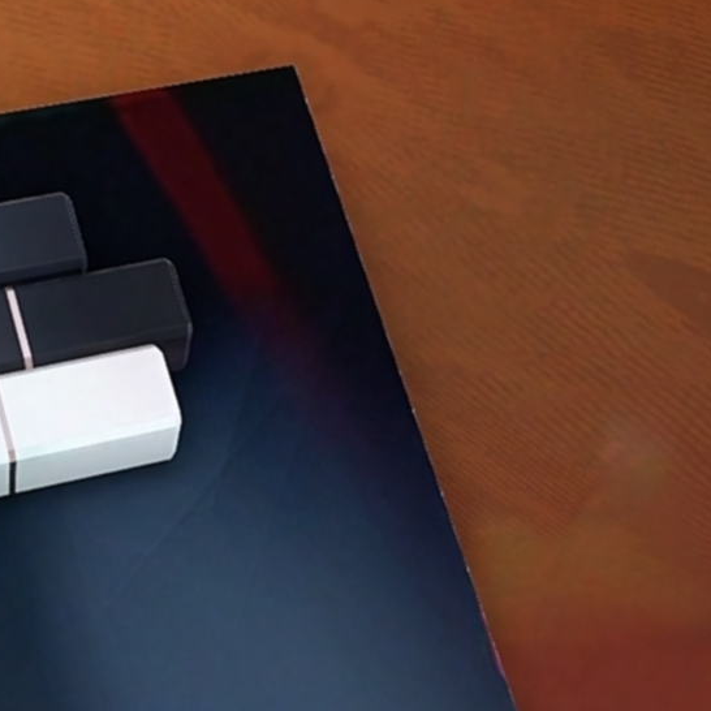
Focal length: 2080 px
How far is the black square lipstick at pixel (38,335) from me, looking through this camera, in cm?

45.0 cm.

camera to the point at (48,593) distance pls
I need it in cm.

44.4 cm.

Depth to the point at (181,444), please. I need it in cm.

46.5 cm.

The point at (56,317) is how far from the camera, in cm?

45.3 cm.

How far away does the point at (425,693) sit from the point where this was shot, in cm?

44.7 cm.

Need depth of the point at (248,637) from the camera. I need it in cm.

44.6 cm.

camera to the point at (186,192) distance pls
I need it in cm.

49.7 cm.

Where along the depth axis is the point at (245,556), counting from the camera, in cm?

45.5 cm.

